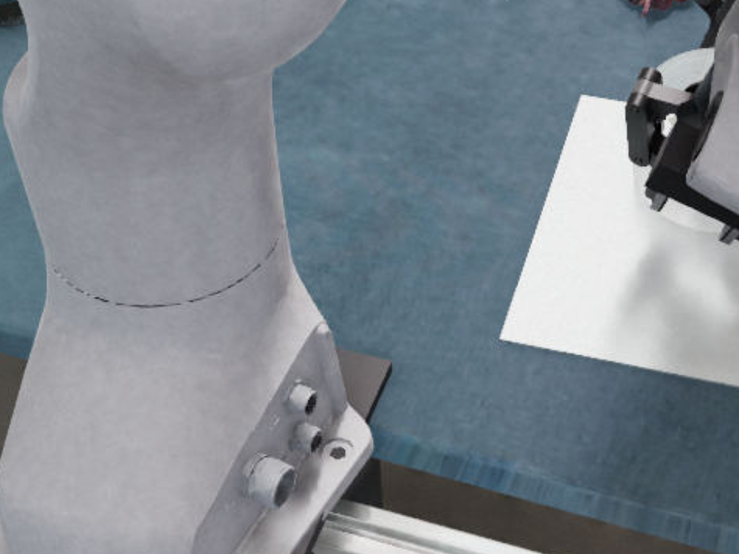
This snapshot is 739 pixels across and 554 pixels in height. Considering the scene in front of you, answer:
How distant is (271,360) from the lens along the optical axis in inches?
25.93

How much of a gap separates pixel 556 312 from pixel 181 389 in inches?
10.00

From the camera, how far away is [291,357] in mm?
667

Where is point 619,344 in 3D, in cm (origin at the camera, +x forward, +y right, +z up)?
(77.6, 14.2, -3.8)

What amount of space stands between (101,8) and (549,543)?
1.203 metres

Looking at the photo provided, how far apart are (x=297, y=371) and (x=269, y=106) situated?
0.465 feet

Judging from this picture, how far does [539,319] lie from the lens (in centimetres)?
79.2

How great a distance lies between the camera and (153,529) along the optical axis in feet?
2.053

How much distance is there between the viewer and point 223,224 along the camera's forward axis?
0.598 metres

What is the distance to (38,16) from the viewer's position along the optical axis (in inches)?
19.16

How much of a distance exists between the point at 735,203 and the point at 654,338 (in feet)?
0.608

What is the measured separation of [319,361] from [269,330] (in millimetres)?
48

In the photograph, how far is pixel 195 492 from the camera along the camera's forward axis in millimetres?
631

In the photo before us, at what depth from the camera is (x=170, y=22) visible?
1.450 ft

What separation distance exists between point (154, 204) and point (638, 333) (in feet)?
1.059

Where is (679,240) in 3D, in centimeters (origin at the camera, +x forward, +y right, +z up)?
(83.3, 18.8, 2.2)

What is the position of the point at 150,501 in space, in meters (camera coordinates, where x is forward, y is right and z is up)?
(0.627, -0.098, -0.102)

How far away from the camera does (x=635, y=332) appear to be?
2.565ft
